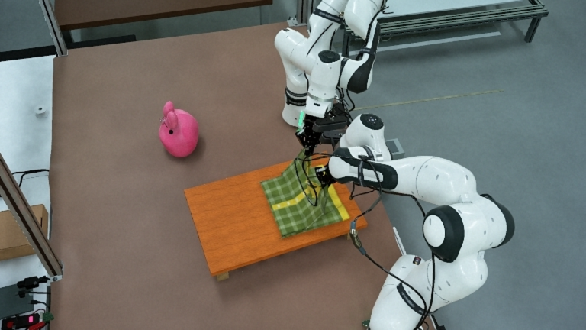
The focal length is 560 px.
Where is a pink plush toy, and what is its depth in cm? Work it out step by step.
Location: (183, 136)
Opposite edges: (160, 120), (195, 144)
Span in the image = sqrt((195 - 160)**2 + (144 - 120)**2) = 42 px
True span ~ 16.4 cm
Distance from the camera = focal length * true span / span in the image = 560 * 16.4 / 42 = 218.7 cm
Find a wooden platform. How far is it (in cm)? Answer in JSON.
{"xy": [232, 211], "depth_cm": 194.3}
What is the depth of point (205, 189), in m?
2.00
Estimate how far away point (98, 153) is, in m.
2.24
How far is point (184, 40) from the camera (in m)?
2.73
